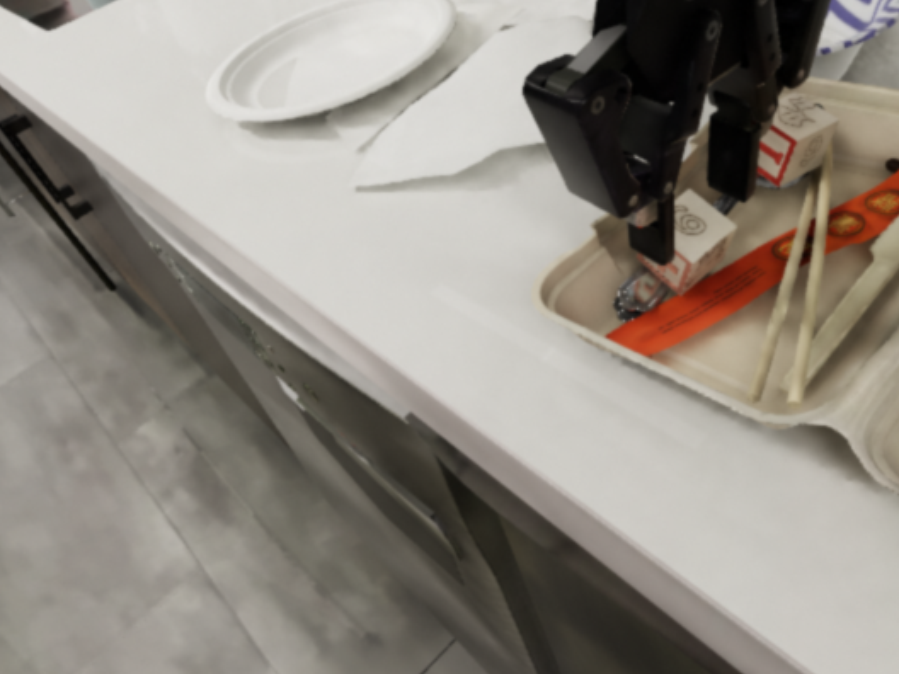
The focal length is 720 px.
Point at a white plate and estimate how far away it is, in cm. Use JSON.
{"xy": [375, 33], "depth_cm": 67.6}
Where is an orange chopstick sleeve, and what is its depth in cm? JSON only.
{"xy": [882, 201], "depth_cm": 35.2}
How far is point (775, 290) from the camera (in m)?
0.340
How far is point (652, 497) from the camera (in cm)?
28.6
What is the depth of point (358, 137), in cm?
54.1
